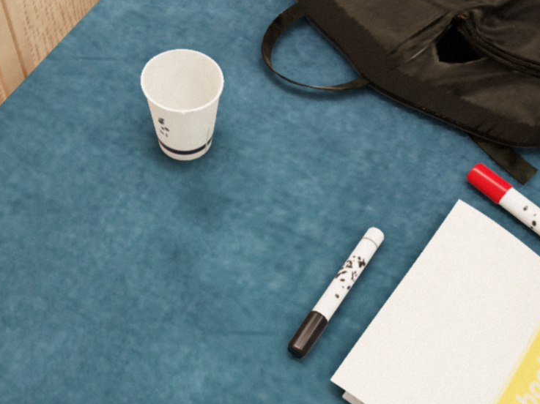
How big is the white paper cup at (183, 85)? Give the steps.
True size ≈ 10.5 cm
Opposite edges: (172, 49), (204, 152)
Apparent size = √((204 − 172)² + (152 − 49)²) = 108 px
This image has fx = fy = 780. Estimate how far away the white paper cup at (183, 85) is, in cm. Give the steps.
Distance = focal length × true size ÷ apparent size = 780 × 10.5 ÷ 108 = 75.8 cm
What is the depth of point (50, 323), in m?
0.66
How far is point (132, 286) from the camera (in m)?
0.68
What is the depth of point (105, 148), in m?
0.76
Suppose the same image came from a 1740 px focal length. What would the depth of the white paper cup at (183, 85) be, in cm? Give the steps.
Distance = focal length × true size ÷ apparent size = 1740 × 10.5 ÷ 108 = 169.2 cm
